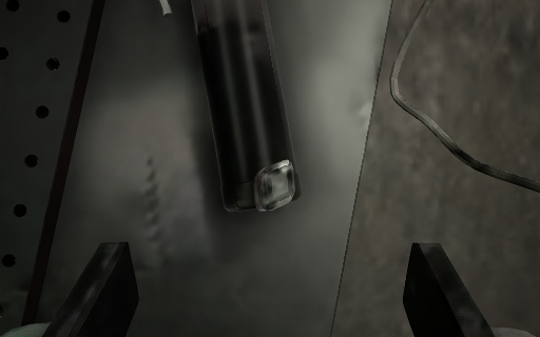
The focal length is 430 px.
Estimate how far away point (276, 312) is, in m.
0.24
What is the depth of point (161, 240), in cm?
23.5
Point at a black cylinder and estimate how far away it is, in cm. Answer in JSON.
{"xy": [257, 184], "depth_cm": 19.1}
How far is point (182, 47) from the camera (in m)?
0.24
